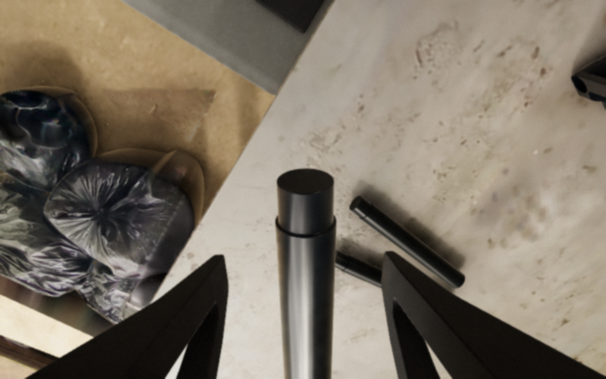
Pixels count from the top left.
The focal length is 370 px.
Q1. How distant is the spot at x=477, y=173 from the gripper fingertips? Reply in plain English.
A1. The distance separating the spot at x=477, y=173 from the fingertips is 25.7 centimeters.

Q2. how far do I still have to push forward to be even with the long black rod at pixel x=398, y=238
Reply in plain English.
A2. Only counting the approach direction, the long black rod at pixel x=398, y=238 is forward of the fingertip plane by 17.8 centimeters.

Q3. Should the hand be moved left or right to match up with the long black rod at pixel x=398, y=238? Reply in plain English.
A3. With the gripper as reference, the long black rod at pixel x=398, y=238 sits to the right.

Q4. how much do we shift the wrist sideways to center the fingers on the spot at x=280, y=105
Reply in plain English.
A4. Centering the tool tip on the spot at x=280, y=105 calls for a sideways translation of 1.6 centimeters left.

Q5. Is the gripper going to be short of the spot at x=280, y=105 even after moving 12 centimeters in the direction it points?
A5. Yep

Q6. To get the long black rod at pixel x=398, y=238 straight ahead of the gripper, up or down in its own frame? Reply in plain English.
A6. For pointing at the long black rod at pixel x=398, y=238, the required vertical shift in the tool frame is down.

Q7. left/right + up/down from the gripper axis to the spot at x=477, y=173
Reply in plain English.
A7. The in-plane displacement from the gripper axis to the spot at x=477, y=173 amounts to 15.2 centimeters right and 6.6 centimeters down.

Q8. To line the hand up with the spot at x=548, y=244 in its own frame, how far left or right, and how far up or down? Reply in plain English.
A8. The sideways and vertical offset from the gripper's axis to the spot at x=548, y=244 is 23.6 centimeters right and 14.0 centimeters down.

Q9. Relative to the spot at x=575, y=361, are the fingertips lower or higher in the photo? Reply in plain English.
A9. In the photo, the fingertips appear higher than the spot at x=575, y=361.

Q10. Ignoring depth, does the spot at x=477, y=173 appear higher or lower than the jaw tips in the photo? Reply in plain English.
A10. The spot at x=477, y=173 is higher in the photo.

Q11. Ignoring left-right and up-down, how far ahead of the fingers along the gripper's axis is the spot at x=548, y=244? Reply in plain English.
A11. Ignoring sideways offset, the spot at x=548, y=244 is ahead of the fingertips along the gripper's axis by 19.3 centimeters.

